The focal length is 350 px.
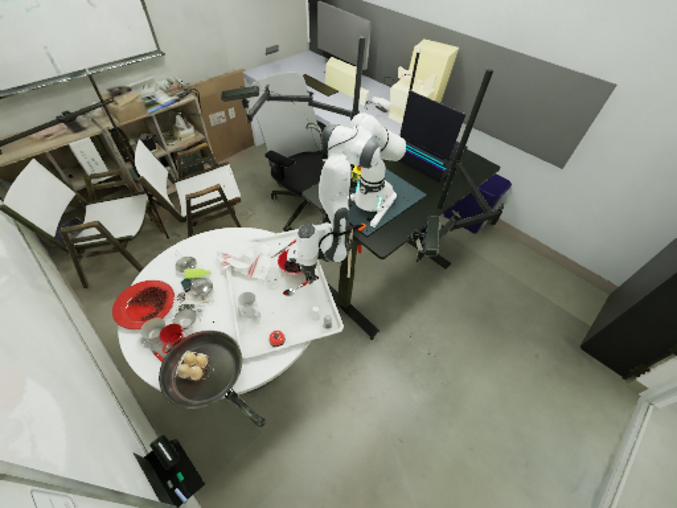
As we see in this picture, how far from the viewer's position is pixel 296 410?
1992 millimetres

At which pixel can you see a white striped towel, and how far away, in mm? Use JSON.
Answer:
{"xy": [232, 252], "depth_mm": 1705}

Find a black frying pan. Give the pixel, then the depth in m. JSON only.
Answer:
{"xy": [218, 349], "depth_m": 1.445}

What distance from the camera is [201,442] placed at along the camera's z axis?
1869 millimetres

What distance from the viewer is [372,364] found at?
218.7 centimetres

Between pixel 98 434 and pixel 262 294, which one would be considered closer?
pixel 98 434

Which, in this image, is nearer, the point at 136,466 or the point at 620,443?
the point at 136,466

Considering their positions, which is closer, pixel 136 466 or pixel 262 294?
pixel 136 466

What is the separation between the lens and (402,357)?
87.52 inches

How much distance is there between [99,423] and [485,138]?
285.2 centimetres

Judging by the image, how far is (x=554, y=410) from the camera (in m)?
2.049

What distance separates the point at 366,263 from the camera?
8.885 feet

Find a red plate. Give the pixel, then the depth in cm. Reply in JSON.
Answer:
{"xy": [128, 318], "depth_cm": 152.3}

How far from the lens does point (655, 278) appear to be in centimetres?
189.9

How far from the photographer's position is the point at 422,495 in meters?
1.756

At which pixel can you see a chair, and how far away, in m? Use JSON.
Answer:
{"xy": [209, 195], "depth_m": 2.605}

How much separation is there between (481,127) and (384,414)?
2164 mm

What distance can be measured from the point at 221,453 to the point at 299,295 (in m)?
0.989

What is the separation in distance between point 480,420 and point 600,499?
630 mm

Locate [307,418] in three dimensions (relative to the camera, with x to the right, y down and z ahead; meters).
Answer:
(-0.177, 0.936, 1.967)

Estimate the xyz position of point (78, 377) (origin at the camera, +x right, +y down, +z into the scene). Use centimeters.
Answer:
(-91.2, 43.4, 121.3)
